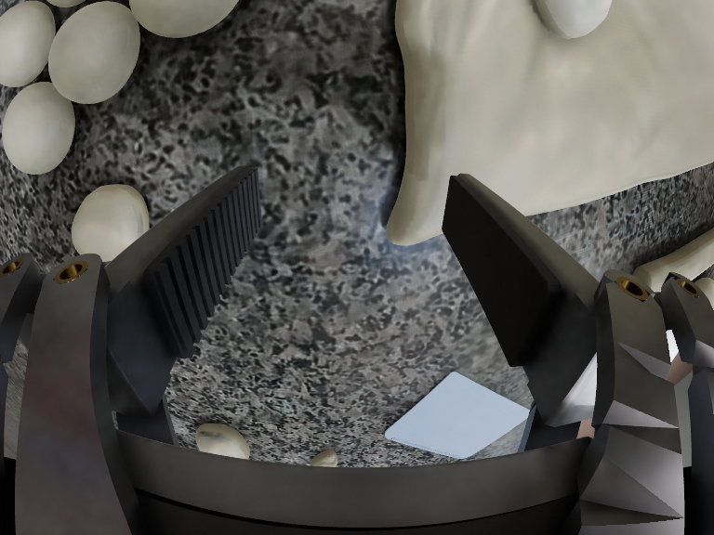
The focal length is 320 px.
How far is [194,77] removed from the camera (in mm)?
119

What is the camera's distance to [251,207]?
93 mm

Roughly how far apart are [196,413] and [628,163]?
0.352 m

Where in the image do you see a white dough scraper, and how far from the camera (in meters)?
[440,421], 0.243 meters

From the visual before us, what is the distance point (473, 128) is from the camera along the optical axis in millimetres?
116

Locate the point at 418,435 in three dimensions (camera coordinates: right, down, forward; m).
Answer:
(0.054, 0.146, 0.250)

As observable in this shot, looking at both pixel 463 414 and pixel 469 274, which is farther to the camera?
pixel 463 414

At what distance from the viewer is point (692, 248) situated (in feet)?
0.548

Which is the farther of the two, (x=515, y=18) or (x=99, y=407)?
(x=515, y=18)

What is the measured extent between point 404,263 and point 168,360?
13.8 cm

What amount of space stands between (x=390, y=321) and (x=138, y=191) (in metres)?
0.164

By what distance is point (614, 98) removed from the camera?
107mm

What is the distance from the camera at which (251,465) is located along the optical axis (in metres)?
0.020

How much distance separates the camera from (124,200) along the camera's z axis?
0.419 feet

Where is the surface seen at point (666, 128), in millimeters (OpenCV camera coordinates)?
(182, -82, 112)

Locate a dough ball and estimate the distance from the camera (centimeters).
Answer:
(27, 128), 8.5 centimeters

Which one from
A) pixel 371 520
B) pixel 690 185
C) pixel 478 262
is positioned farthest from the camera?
pixel 690 185

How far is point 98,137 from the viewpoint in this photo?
12.4 centimetres

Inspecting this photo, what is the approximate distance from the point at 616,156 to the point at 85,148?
289 mm
